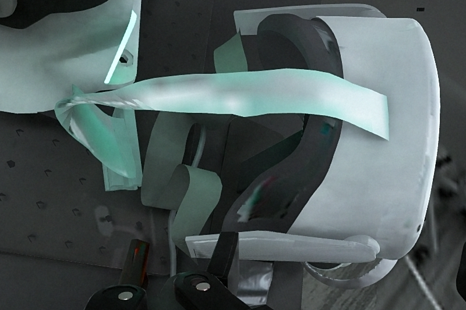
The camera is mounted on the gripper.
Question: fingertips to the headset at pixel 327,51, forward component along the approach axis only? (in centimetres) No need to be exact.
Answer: The gripper's remaining advance to be level with the headset at pixel 327,51 is 12 centimetres.

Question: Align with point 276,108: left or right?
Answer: Relative to my fingers, point 276,108 is on my left.

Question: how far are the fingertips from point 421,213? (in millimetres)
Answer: The Euclidean distance from the gripper fingertips to point 421,213 is 75 millimetres.

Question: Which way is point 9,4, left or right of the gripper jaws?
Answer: Horizontally, point 9,4 is offset from the gripper to the left.

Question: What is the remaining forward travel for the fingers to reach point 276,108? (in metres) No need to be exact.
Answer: Projected onto the approach axis, the distance from the fingertips to point 276,108 comes to 0.07 metres.

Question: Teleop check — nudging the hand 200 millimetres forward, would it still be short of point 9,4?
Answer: no

